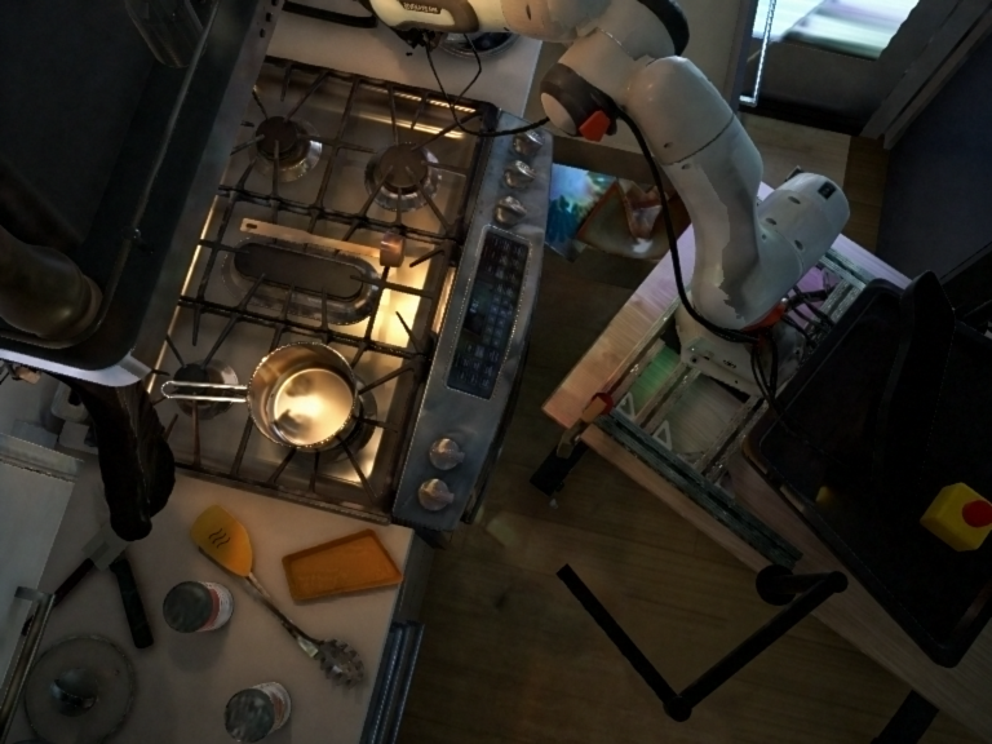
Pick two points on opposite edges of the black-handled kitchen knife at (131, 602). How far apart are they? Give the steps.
True span ≈ 15.6 cm
Opposite edges: (116, 556), (146, 648)
Apparent span = √((146 − 116)² + (648 − 556)²) = 97 px
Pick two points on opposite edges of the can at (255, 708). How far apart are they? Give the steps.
True span ≈ 7.2 cm
Opposite edges: (246, 688), (268, 733)
Apparent span = √((268 − 246)² + (733 − 688)²) = 50 px
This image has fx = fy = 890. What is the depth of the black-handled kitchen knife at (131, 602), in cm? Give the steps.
Depth = focal length × true span ÷ apparent span = 890 × 15.6 ÷ 97 = 143.1 cm
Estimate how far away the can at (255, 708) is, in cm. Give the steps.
Depth = focal length × true span ÷ apparent span = 890 × 7.2 ÷ 50 = 128.2 cm
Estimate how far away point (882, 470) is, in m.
1.272
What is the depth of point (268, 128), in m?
1.643
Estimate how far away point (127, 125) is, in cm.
75.9
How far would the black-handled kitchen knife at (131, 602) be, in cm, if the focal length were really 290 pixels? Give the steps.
Depth = focal length × true span ÷ apparent span = 290 × 15.6 ÷ 97 = 46.6 cm
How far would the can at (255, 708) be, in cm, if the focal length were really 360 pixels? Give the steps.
Depth = focal length × true span ÷ apparent span = 360 × 7.2 ÷ 50 = 51.8 cm
